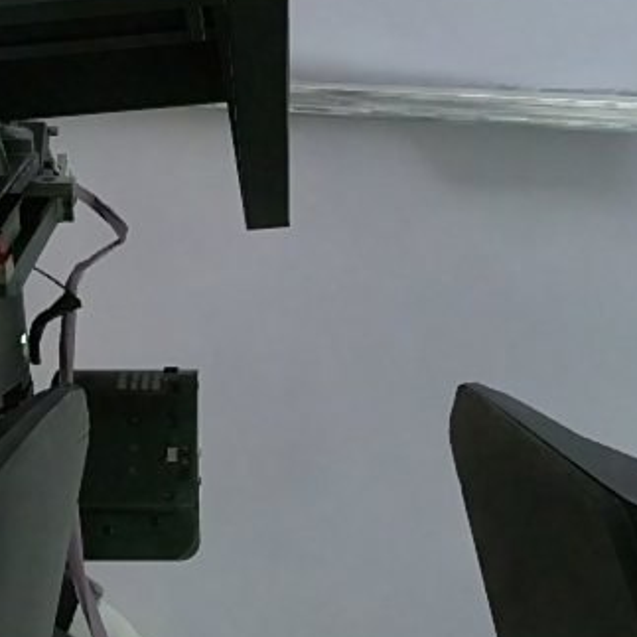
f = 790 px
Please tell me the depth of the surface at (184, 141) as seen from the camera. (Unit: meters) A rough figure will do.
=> About 0.88 meters.
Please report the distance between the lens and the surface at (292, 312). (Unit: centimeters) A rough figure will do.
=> About 82 centimeters.
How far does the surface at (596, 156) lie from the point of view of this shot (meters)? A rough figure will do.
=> About 0.94 meters.
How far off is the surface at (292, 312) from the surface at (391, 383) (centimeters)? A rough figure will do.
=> About 12 centimeters.
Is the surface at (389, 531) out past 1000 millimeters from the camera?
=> No.
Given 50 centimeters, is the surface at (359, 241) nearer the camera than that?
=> No.
